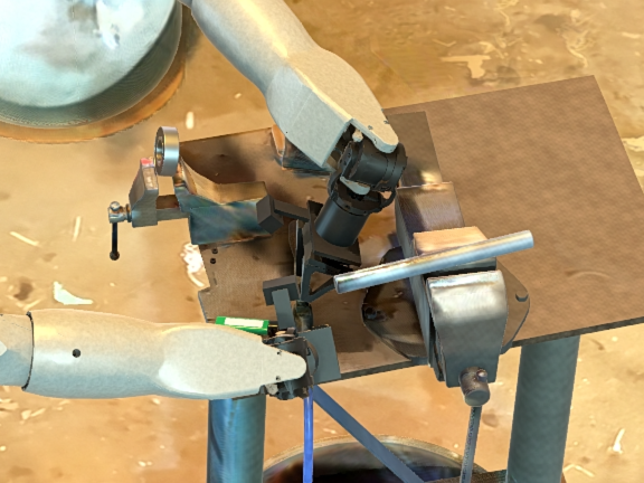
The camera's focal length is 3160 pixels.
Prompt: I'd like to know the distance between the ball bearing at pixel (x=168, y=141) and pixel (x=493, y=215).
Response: 1.5 feet.

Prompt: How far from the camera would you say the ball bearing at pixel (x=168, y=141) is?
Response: 13.5 feet.

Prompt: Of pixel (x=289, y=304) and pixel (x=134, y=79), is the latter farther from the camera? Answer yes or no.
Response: Yes.

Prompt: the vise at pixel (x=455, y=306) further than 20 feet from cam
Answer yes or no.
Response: No.

